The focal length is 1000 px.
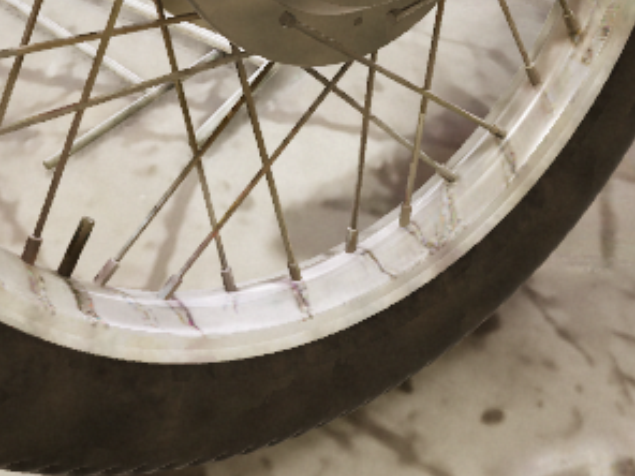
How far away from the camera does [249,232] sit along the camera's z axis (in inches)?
25.74

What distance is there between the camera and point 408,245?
0.555 meters

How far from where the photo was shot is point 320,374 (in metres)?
0.516

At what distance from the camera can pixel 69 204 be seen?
2.150ft

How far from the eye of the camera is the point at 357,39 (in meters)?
0.453

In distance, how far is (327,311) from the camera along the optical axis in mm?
519

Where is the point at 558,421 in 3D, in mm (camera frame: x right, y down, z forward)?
(138, 104, 583)

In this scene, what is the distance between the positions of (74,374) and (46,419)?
0.069 ft

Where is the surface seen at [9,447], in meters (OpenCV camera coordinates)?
(-0.126, 0.085, 0.416)

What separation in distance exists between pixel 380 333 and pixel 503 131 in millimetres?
139

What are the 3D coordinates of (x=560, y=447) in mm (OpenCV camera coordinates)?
(137, 117, 572)

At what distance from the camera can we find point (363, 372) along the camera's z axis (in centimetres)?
53.5

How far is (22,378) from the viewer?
1.331 feet

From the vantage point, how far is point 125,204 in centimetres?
66.0
